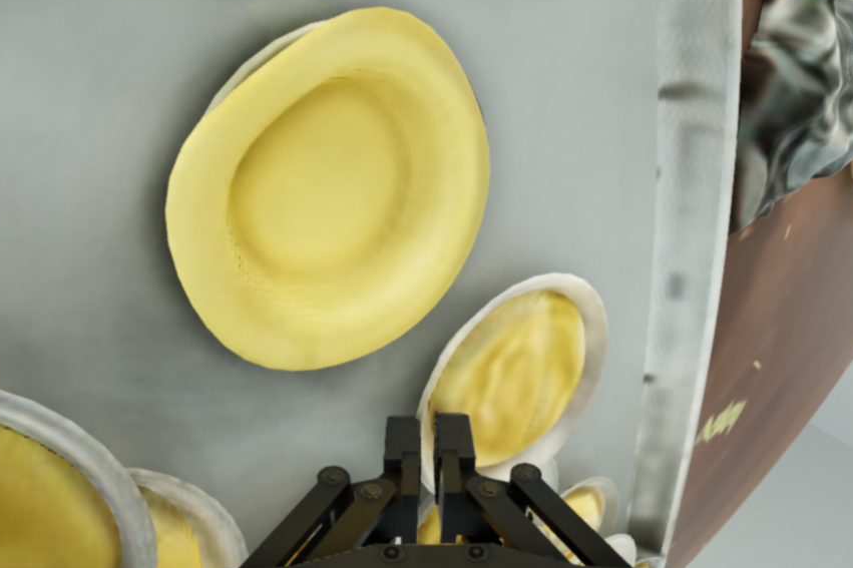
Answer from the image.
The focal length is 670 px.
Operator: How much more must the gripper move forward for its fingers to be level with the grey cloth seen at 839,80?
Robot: 11.0 cm
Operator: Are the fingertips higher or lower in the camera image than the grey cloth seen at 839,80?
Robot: Lower
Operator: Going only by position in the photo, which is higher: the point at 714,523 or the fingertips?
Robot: The fingertips
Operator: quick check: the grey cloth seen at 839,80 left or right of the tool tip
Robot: Right
